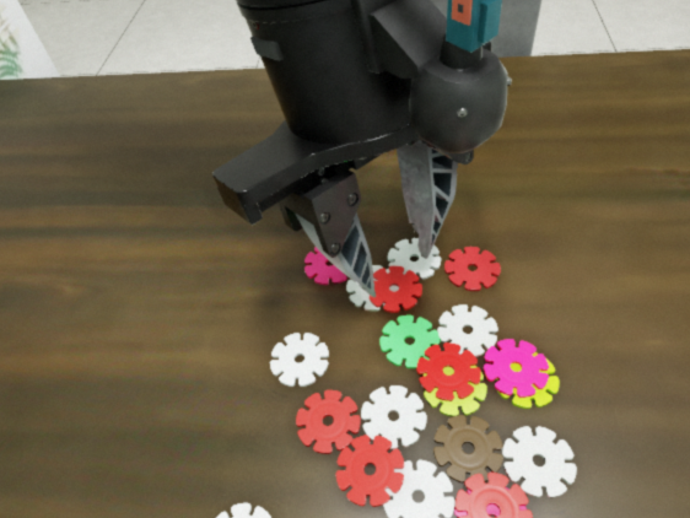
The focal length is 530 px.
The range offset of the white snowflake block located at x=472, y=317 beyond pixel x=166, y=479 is 39 millimetres.
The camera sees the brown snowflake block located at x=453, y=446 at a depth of 251 millimetres.
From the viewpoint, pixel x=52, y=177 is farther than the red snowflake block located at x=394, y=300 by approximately 106 millimetres.
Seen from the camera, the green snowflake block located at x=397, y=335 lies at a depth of 291 millimetres.
